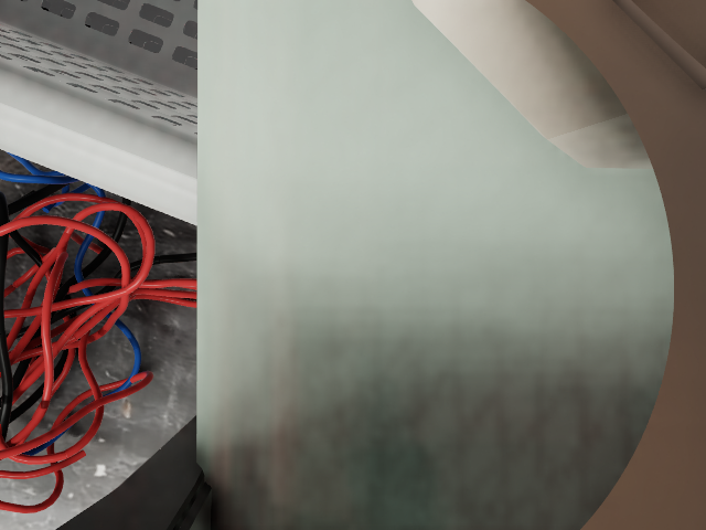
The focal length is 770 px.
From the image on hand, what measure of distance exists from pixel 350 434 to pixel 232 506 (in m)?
0.016

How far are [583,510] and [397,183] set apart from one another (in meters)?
0.041

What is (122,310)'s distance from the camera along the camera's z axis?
0.252 meters

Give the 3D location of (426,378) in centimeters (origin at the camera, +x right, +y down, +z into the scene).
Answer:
(0.8, 1.2, 8.5)

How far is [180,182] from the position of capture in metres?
0.159

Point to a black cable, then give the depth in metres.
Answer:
[45, 190], 0.234 metres

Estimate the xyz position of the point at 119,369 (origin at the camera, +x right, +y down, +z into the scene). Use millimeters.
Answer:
(-88, 39, 291)

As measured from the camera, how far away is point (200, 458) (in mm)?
92

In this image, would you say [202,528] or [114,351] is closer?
[202,528]

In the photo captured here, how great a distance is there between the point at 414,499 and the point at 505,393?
0.015 metres

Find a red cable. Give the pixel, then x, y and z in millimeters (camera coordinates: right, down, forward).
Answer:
(159, 294), at (-65, 10, 259)

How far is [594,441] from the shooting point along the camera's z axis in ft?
0.277

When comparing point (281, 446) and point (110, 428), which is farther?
point (110, 428)

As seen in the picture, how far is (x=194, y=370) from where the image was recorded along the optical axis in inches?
11.47

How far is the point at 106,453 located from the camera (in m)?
0.290

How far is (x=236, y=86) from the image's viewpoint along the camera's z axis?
89 mm

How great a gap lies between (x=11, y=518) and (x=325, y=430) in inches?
9.89

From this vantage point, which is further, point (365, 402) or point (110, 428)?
point (110, 428)

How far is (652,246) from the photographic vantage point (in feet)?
0.283
